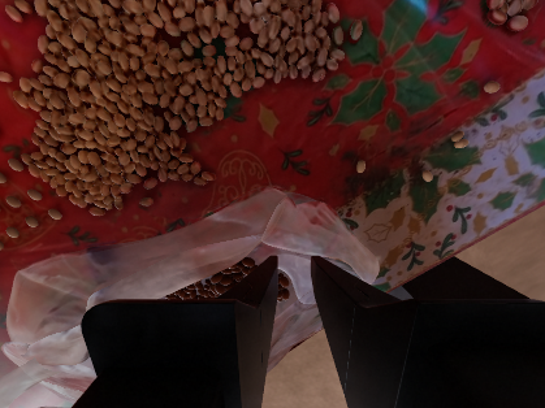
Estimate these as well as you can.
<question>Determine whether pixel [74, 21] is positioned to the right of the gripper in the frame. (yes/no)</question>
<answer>no</answer>
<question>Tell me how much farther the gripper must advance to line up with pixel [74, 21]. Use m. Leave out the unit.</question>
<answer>0.049</answer>
